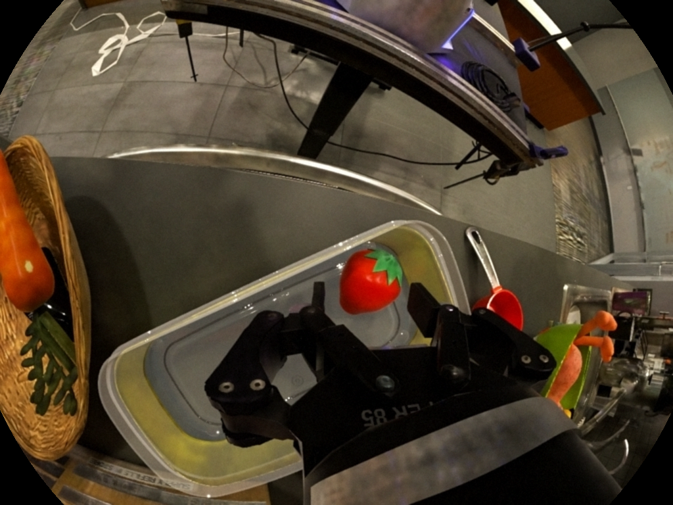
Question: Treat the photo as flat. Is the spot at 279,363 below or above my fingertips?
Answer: Below.

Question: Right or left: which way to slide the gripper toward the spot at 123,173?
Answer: Left.

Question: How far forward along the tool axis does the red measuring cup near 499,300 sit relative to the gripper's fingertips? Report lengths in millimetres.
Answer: Approx. 51mm.

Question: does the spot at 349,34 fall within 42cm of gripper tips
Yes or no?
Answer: Yes.

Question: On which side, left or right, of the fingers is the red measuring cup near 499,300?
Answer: Right.

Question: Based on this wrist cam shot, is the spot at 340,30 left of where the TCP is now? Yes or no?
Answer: Yes.

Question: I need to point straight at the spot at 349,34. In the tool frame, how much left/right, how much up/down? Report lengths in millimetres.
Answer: Right: 1mm / up: 251mm.

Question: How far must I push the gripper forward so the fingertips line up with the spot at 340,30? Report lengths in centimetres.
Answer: Approx. 10.5cm.

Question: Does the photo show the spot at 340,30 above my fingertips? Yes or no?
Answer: Yes.

